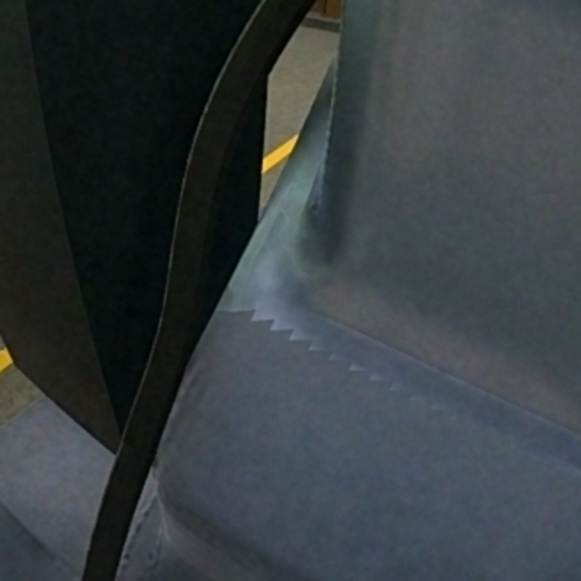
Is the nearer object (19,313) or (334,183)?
(334,183)

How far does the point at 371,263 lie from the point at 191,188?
0.212ft

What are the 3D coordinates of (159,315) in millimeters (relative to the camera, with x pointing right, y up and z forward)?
(-68, -14, 234)

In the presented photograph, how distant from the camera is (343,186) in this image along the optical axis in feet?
0.446

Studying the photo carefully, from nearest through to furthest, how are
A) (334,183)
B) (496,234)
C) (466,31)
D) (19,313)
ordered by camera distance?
(466,31) < (496,234) < (334,183) < (19,313)

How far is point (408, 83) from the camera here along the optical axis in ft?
0.339

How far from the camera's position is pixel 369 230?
136mm

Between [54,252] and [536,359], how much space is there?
0.178 meters

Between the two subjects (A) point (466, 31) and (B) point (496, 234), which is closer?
(A) point (466, 31)

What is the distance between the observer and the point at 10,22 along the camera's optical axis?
9.7 cm

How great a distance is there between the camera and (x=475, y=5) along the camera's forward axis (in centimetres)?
8.4

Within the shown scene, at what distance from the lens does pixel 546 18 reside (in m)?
0.078

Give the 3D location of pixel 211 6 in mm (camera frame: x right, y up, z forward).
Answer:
(-28, 116, 160)

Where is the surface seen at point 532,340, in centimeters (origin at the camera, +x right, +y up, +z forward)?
(7.5, -1.7, 13.0)

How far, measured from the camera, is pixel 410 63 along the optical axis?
0.100m

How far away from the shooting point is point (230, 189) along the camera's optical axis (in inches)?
9.55

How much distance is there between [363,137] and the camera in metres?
0.121

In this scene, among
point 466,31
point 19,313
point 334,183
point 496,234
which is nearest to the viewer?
point 466,31

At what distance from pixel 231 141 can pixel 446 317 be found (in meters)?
0.090

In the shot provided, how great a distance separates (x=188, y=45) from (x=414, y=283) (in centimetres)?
12.4

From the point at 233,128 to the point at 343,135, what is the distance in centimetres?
3.8

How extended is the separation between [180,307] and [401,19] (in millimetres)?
118

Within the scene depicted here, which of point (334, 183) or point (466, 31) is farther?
point (334, 183)
